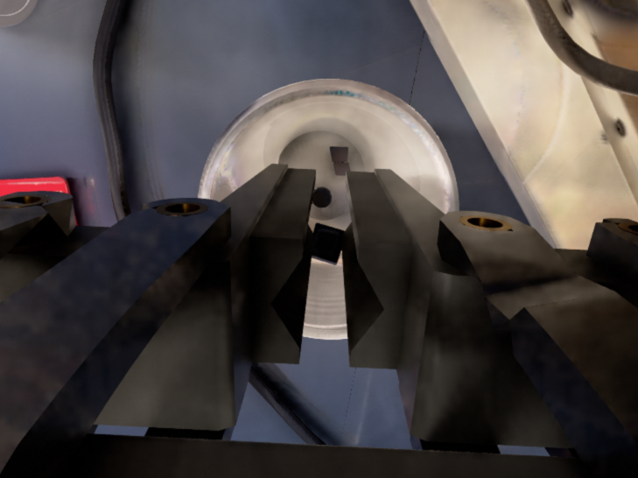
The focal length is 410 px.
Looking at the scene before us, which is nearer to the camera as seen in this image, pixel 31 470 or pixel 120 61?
pixel 31 470

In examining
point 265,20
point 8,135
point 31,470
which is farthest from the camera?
point 8,135

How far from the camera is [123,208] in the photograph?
0.652ft

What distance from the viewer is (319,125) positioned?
0.616ft

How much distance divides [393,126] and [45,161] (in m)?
0.176

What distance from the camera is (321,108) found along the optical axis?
141 millimetres

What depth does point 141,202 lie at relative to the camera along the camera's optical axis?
21.0cm

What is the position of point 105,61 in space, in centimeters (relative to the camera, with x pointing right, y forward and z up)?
(-9.1, 17.7, 7.5)

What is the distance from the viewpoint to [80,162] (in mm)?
204

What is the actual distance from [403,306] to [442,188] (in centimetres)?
6.2

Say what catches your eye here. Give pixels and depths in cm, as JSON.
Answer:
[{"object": "black cable", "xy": [114, 2], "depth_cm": 17.1}, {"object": "small black square block", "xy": [324, 235], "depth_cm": 11.6}]

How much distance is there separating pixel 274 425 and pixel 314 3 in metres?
0.230

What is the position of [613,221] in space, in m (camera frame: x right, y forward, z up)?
(0.037, 0.052, 0.002)

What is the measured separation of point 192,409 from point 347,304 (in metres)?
0.035

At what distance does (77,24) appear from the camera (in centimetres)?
18.3

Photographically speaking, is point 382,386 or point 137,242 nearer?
point 137,242

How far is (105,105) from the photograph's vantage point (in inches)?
7.18

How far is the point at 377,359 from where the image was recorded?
65 mm
